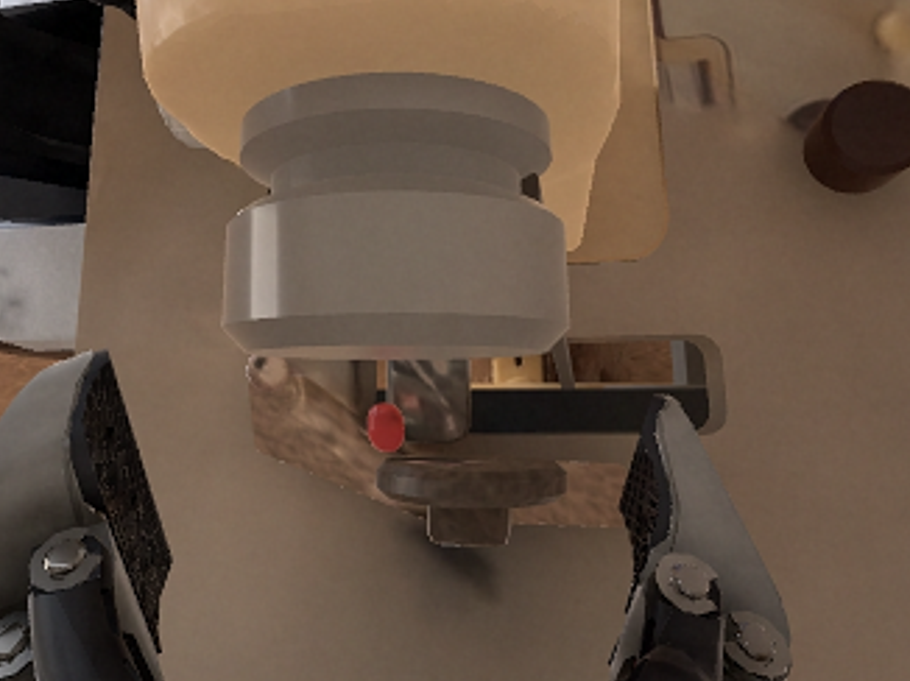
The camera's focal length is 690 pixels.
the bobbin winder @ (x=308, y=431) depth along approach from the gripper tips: 11 centimeters
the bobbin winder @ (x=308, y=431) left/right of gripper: left
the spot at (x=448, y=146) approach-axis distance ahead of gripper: 1 centimeter
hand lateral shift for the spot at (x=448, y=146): 1 centimeter right
